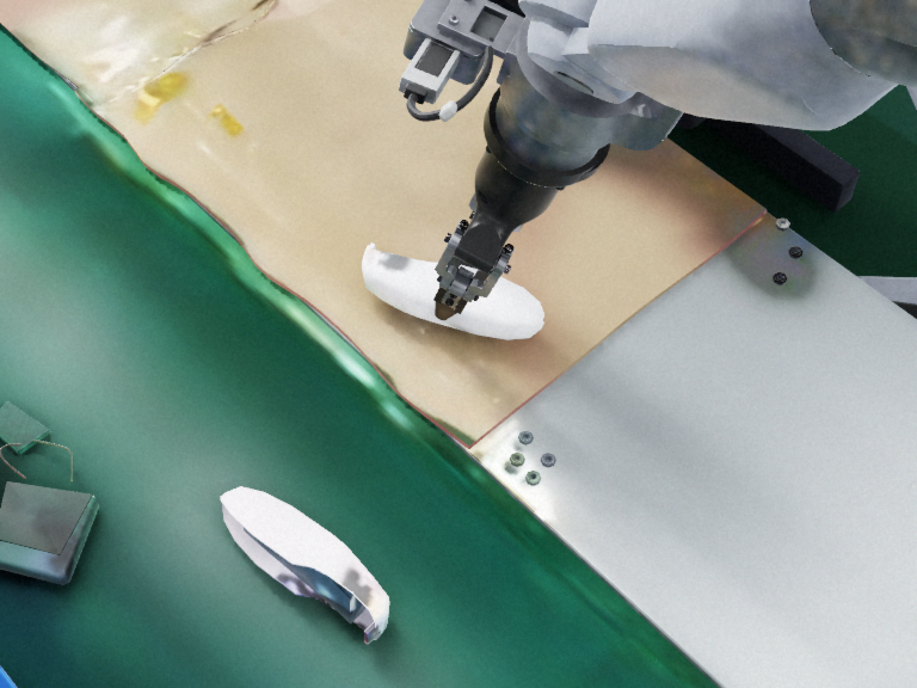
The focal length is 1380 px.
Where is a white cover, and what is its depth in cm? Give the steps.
Location: (289, 554)
Endpoints: (220, 498), (388, 617)
Size in pixels = √((388 − 220)² + (617 − 498)²) = 206 px
Actual size ≈ 13.1 cm
Distance from the camera = focal length × actual size ÷ size in pixels = 1380 × 13.1 ÷ 206 = 87.8 cm
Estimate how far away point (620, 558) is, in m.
0.86
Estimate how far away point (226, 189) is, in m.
1.03
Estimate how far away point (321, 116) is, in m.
1.07
